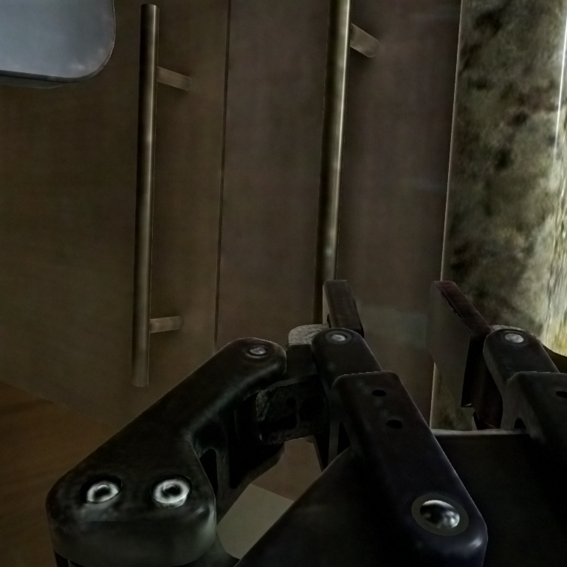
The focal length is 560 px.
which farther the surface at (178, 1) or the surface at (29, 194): The surface at (29, 194)
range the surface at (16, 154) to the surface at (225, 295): 25.1 cm
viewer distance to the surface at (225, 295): 31.1 cm
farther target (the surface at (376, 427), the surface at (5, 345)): The surface at (5, 345)
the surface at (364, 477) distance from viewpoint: 8.4 cm
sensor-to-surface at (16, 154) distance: 44.5 cm
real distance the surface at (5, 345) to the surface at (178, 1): 31.2 cm
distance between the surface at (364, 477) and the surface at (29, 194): 42.2 cm
